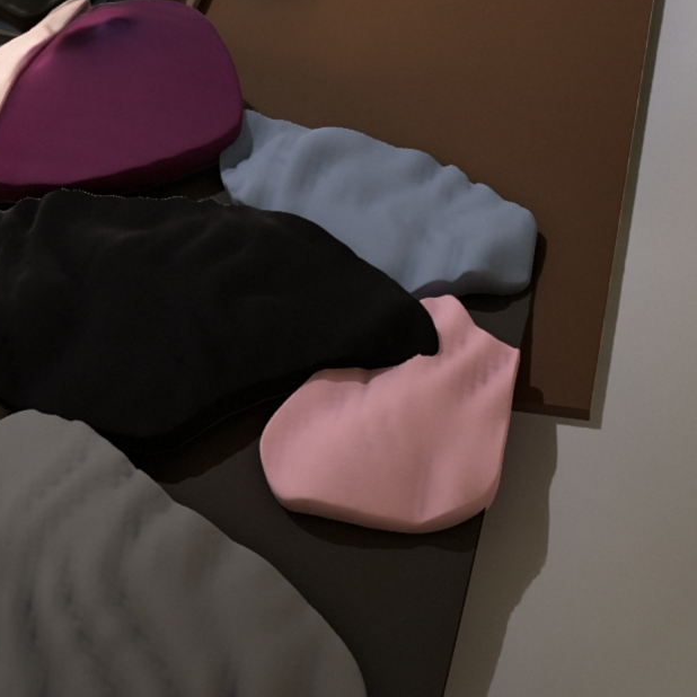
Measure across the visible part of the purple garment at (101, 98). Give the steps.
True span: about 19.1 cm
Edge pixels: (5, 104), (241, 91)
Span in the image = sqrt((241 - 5)^2 + (104 - 91)^2) = 236 px
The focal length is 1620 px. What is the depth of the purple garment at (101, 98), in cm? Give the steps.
Distance from the camera = focal length * true span / span in the image = 1620 * 19.1 / 236 = 131.1 cm
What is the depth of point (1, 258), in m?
1.19
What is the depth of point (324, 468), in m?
1.08
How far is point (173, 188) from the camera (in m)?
1.29
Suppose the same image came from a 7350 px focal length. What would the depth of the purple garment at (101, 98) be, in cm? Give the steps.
Distance from the camera = focal length * true span / span in the image = 7350 * 19.1 / 236 = 594.9 cm
